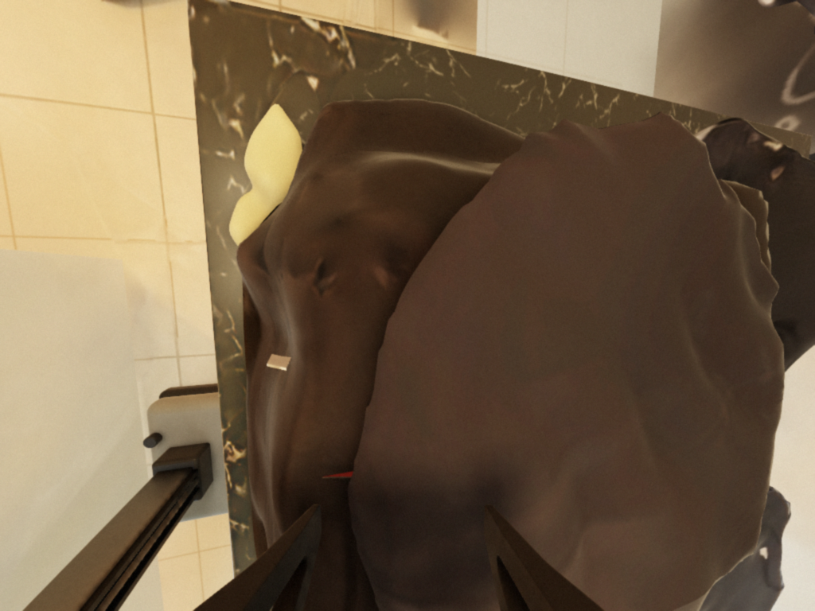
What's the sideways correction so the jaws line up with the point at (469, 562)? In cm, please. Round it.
Right by 3 centimetres

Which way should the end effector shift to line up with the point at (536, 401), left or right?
Right

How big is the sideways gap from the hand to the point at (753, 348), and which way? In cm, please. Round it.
Right by 21 centimetres

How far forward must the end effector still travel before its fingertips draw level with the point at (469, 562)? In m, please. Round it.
Around 0.01 metres

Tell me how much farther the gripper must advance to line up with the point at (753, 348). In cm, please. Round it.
Around 5 centimetres

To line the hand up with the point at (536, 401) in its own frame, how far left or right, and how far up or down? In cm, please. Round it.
Right by 6 centimetres and up by 4 centimetres

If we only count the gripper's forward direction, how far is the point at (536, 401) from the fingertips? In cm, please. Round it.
Around 2 centimetres

